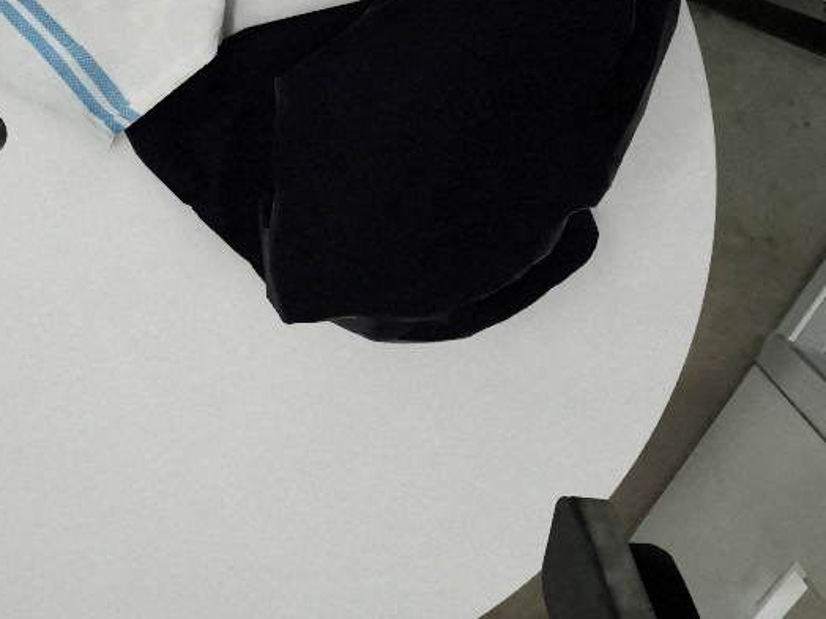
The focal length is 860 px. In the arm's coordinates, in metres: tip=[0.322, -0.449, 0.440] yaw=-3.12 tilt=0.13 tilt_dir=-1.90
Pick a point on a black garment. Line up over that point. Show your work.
Black garment: at (535, 60)
Spot straight below the gripper: (275, 1)
Offset right in the image ≈ 0.145 m
Offset up in the image ≈ -0.019 m
Image right, in the arm's axes = (cos(yaw), sin(yaw)) = (cos(-3.12), sin(-3.12)) = (-1.000, -0.022)
Image up, in the arm's axes = (-sin(yaw), cos(yaw)) = (0.022, -1.000)
Move = offset right × image right + offset up × image up = 0.145 × (-1.000, -0.022) + (-0.019) × (0.022, -1.000) = (-0.145, 0.016) m
Target = tip + move = (0.322, -0.449) + (-0.145, 0.016) = (0.177, -0.433) m
Length of the move = √((-0.145)² + 0.016²) = 0.146 m
Lined up already (within 0.02 m)? 0.146 ≥ 0.02, so no
